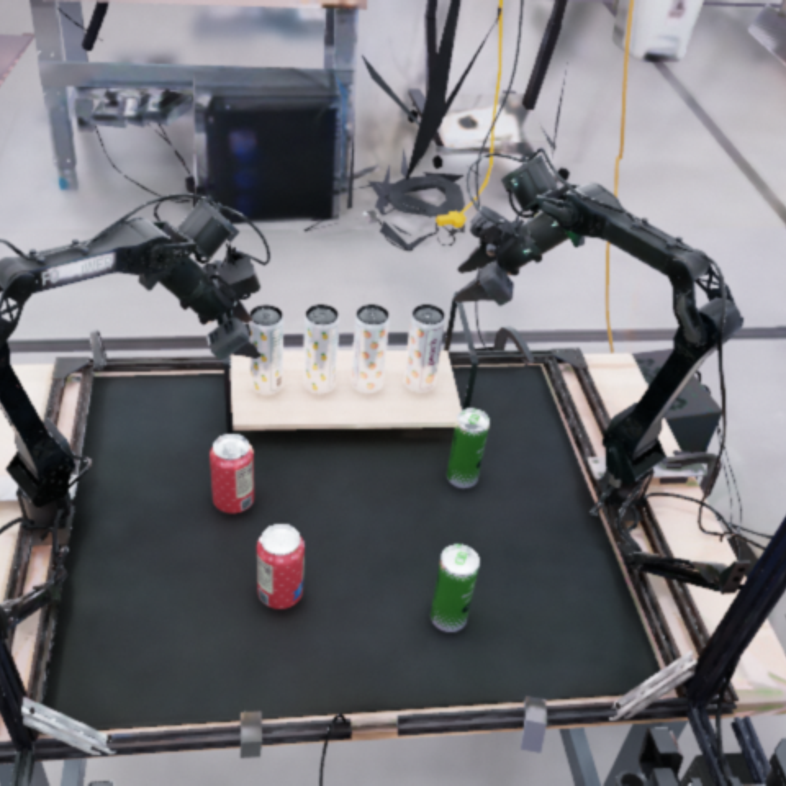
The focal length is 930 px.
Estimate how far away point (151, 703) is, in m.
1.216
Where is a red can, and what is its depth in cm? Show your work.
Pixel: (226, 493)
Edge pixels: (231, 434), (231, 512)
Size in the image = 512 - 434 = 78 px
Physical size: about 12.5 cm
Distance from the camera = focal length * physical size / size in the image = 930 * 12.5 / 78 = 149.0 cm
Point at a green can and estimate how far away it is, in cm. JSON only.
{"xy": [459, 557], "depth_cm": 126.2}
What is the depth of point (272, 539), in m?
1.282
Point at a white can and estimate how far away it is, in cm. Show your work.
Pixel: (362, 364)
Edge pixels: (365, 392), (373, 304)
Size in the image = sqrt((373 - 365)^2 + (392 - 304)^2) = 88 px
Physical size: about 15.7 cm
Distance from the camera = focal length * physical size / size in the image = 930 * 15.7 / 88 = 165.9 cm
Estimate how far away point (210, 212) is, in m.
1.297
